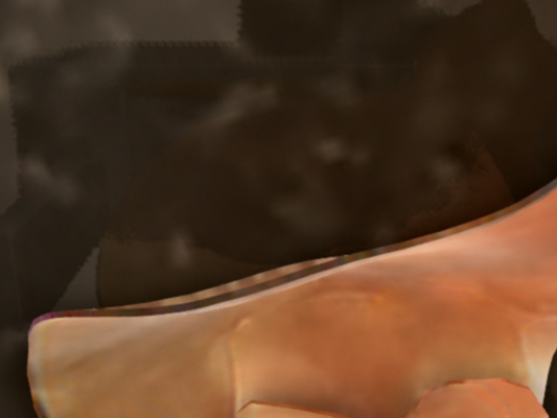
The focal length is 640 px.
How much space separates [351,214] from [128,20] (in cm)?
3.4

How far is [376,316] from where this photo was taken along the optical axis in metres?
0.079

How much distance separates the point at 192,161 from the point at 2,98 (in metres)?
0.023

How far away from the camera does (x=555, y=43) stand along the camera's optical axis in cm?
7.1

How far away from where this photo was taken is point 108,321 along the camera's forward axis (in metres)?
0.062

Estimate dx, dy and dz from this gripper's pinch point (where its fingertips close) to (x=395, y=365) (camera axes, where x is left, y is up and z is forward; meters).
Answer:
(-0.011, -0.001, 0.012)

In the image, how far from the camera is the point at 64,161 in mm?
75

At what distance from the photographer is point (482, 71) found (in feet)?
0.237

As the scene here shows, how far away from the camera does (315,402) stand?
3.29 inches

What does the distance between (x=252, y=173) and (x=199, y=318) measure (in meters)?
0.018

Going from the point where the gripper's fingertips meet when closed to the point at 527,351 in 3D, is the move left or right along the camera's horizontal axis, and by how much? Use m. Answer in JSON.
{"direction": "right", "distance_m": 0.026}

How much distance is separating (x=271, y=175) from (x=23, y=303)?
1.41 inches

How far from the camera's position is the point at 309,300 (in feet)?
0.257

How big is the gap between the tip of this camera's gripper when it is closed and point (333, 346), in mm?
12

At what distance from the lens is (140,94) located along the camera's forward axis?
72 millimetres

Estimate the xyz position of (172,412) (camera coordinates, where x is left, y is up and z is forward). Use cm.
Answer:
(1.3, -2.5, 7.7)

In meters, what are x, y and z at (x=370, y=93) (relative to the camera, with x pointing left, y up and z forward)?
(-0.010, 0.013, 0.073)

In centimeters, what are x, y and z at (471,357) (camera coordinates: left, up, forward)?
(-2.4, -1.8, 7.9)

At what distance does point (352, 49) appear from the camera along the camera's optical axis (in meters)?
0.071
